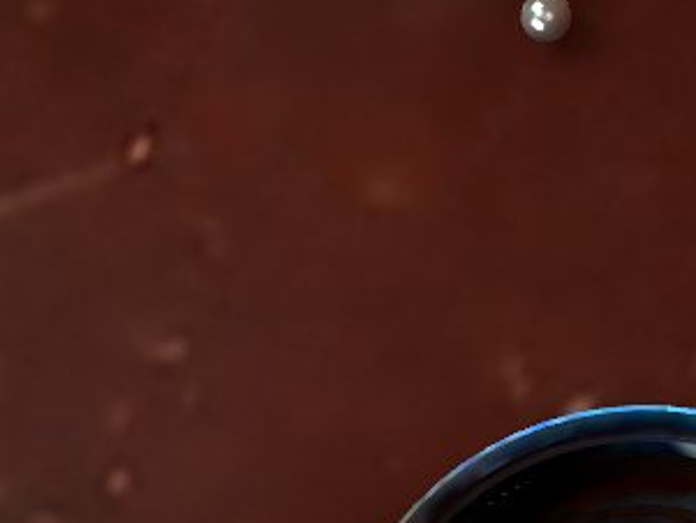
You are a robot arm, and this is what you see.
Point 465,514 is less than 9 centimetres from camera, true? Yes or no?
no
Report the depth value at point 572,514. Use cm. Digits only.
15.3
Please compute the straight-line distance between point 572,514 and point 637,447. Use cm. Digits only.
1.0
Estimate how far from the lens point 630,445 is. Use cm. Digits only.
14.5
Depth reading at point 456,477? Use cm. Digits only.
14.2
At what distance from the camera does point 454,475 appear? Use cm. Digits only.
14.2
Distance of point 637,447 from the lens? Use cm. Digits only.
14.5
